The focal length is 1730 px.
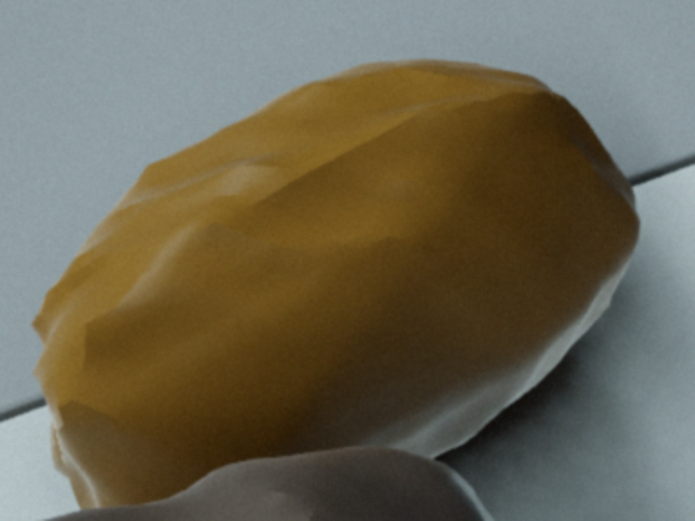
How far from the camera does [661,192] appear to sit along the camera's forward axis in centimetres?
42.2

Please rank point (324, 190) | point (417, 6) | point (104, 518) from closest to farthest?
1. point (104, 518)
2. point (324, 190)
3. point (417, 6)

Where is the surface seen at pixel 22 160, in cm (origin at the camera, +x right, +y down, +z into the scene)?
(-8.1, -2.5, 43.5)

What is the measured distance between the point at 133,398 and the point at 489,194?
0.075m

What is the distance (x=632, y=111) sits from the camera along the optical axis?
0.434 metres

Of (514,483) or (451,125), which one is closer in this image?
(451,125)

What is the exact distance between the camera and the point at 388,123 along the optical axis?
1.030 feet

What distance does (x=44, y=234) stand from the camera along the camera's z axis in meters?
0.424

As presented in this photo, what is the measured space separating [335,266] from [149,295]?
0.033m

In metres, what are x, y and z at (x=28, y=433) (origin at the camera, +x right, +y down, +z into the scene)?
(-0.073, 0.039, 0.399)

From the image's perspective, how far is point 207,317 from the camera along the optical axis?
30.8 cm

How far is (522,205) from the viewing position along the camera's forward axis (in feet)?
1.072

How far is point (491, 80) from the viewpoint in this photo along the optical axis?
0.326 m

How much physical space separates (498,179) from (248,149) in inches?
1.84

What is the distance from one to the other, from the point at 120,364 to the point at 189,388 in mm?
13

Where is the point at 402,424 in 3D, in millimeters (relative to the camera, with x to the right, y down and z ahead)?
(11, 33, 345)

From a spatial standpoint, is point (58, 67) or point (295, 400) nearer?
point (295, 400)

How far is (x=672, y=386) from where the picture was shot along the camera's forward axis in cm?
39.7

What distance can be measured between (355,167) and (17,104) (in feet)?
0.518

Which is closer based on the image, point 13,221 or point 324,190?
point 324,190

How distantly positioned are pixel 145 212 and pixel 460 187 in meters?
0.058

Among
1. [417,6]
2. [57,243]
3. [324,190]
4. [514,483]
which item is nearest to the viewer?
[324,190]

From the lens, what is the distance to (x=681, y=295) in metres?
0.408
